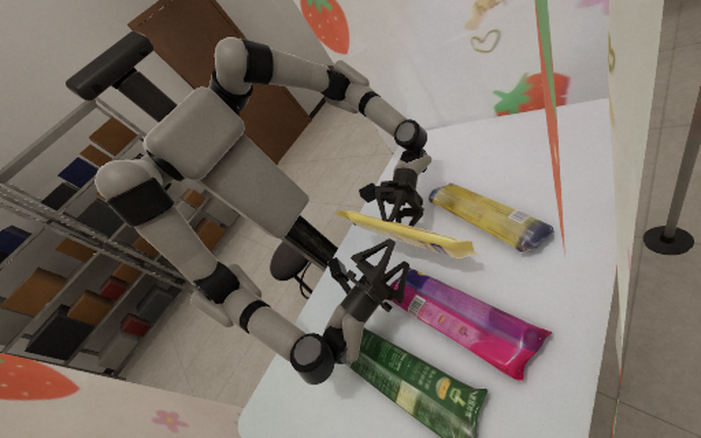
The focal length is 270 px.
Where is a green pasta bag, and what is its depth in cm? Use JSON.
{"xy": [457, 409], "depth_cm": 40.1}
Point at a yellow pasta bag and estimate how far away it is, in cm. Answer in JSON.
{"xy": [381, 226], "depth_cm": 55.2}
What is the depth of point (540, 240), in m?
0.483
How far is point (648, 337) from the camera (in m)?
0.852
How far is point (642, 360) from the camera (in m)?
0.830
